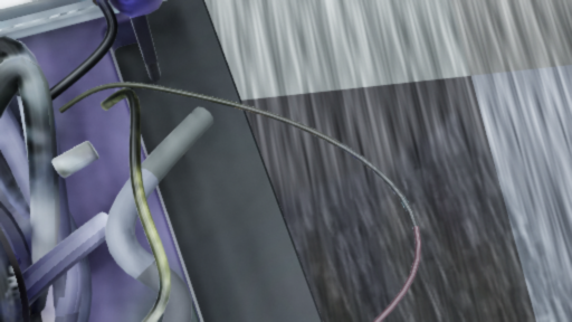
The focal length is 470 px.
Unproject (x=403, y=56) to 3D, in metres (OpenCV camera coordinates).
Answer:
(0.351, -0.311, 1.391)

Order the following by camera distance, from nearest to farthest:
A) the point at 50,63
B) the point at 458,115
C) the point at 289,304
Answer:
the point at 50,63 < the point at 289,304 < the point at 458,115

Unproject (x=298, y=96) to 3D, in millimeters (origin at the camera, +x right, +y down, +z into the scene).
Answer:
(36, -180, 1310)

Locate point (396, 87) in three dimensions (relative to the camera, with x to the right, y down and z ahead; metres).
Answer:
(0.321, -0.213, 1.361)

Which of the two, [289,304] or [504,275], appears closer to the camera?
[289,304]

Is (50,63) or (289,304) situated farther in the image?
(289,304)

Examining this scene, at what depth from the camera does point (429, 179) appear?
1.311 meters

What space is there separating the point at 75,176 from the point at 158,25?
96 millimetres

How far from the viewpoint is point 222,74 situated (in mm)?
251

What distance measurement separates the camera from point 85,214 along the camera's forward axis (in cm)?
20.0

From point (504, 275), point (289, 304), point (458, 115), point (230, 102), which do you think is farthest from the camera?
point (458, 115)

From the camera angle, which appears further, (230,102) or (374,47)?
(374,47)

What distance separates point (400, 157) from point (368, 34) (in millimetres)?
382

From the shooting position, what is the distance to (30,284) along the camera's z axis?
16.3 cm

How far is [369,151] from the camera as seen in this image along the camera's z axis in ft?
4.276

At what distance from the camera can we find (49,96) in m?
0.175

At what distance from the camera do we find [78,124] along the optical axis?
0.208 metres

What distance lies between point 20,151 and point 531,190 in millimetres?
1425

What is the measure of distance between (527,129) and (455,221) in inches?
14.94

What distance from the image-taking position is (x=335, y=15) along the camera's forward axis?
1389 mm

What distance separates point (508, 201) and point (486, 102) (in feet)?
0.985

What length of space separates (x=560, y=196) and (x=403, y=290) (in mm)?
1434

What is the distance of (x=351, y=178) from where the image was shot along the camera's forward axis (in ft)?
4.191
